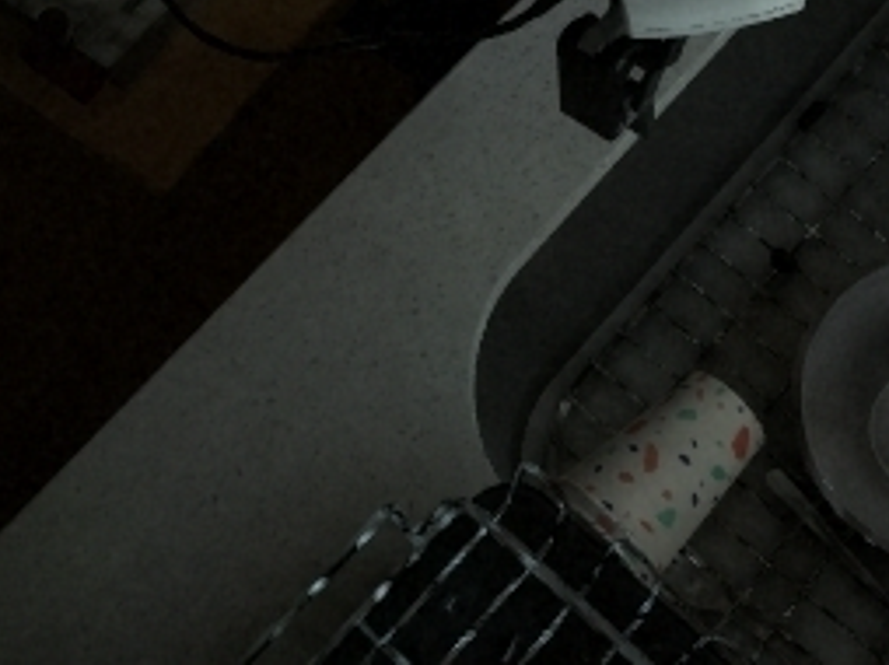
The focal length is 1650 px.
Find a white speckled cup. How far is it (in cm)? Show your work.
Pixel: (638, 467)
Opposite edges: (629, 423), (717, 500)
Span in the image = sqrt((717 - 629)**2 + (500 - 423)**2) = 117 px
True span ~ 6.8 cm
Depth = focal length * true span / span in the image = 1650 * 6.8 / 117 = 95.9 cm
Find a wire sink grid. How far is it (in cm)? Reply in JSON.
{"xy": [810, 120], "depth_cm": 112.2}
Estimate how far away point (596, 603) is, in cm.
73.6
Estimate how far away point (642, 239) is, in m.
1.039
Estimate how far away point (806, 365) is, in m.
0.992
